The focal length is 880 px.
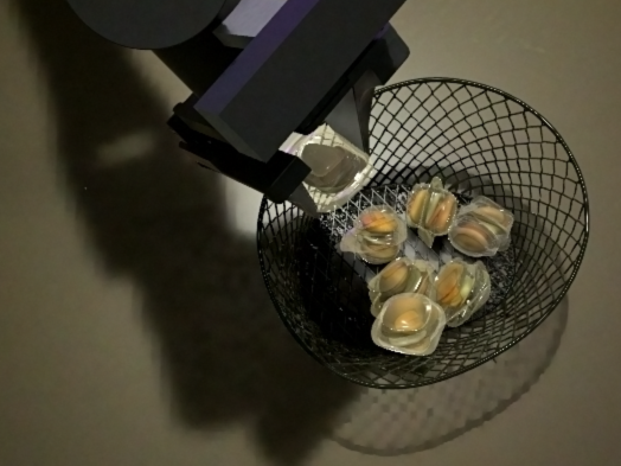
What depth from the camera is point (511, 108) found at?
2.108 ft

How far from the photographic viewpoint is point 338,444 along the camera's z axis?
593 mm

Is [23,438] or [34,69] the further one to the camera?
[34,69]

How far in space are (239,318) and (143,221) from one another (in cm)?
10.0

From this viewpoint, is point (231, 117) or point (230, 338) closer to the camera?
point (231, 117)

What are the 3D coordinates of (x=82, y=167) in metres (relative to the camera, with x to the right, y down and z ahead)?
(-0.167, -0.048, 0.644)

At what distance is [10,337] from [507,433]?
1.150 feet

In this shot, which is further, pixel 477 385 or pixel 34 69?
pixel 34 69

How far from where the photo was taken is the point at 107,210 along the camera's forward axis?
0.636m

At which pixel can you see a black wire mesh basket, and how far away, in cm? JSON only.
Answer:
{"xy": [311, 316], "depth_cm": 60.8}

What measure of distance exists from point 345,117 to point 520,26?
0.268 meters

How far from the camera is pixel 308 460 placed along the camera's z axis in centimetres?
59.1

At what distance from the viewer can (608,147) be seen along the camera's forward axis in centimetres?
63.3

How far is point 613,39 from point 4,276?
18.84 inches

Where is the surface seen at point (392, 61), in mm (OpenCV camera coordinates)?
(35, -74, 376)

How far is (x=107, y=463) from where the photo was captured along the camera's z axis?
595 millimetres

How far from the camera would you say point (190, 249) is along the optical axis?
627 mm

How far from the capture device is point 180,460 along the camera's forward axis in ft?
1.949

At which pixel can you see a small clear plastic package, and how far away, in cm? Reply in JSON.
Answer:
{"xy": [370, 230], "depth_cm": 58.8}
